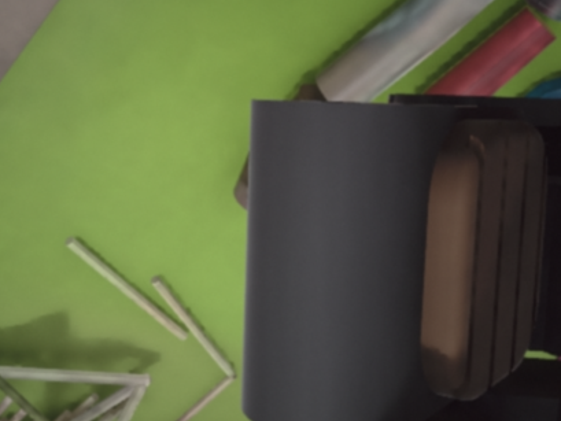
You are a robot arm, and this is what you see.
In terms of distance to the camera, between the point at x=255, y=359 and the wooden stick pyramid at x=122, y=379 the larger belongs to the wooden stick pyramid at x=122, y=379.
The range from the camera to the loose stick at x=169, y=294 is 30.9 cm.
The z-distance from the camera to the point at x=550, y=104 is 6.9 cm.
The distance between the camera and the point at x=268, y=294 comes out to 4.9 cm.
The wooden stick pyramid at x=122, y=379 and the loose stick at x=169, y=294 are 4.4 cm apart.
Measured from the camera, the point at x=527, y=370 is 7.7 cm away.
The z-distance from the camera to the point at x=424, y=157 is 4.9 cm.
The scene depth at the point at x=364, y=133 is 4.6 cm.
